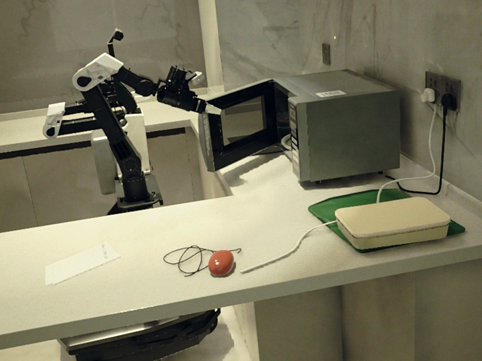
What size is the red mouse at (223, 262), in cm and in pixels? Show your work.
Actual size ≈ 6.3 cm
Opposite edges: (208, 262), (234, 262)
Size in pixels = 234 − 208 = 26 px
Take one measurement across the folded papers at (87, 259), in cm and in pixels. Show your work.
Actual size ≈ 19.3 cm
Opposite edges: (45, 277), (113, 249)
Size in pixels = √((113 − 45)² + (277 − 249)²) = 74 px
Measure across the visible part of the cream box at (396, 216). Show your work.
Actual size ≈ 25.9 cm
Opposite edges: (343, 225), (441, 210)
Size in pixels = √((441 − 343)² + (225 − 210)²) = 99 px
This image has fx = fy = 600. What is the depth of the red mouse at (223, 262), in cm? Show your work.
Distance = focal length × actual size / size in pixels = 600 × 6.3 / 26 = 145.4 cm
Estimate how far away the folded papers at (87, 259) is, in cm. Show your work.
Distance = focal length × actual size / size in pixels = 600 × 19.3 / 74 = 156.5 cm
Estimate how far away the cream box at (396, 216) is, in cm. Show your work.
Distance = focal length × actual size / size in pixels = 600 × 25.9 / 99 = 157.0 cm
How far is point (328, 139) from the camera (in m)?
1.902
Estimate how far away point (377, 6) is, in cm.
206.7
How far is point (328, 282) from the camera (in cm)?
141.2
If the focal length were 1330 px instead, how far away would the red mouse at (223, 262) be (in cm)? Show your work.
Distance = focal length × actual size / size in pixels = 1330 × 6.3 / 26 = 322.3 cm
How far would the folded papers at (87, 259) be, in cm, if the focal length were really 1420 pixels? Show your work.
Distance = focal length × actual size / size in pixels = 1420 × 19.3 / 74 = 370.4 cm
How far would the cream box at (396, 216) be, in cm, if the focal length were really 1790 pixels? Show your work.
Distance = focal length × actual size / size in pixels = 1790 × 25.9 / 99 = 468.3 cm
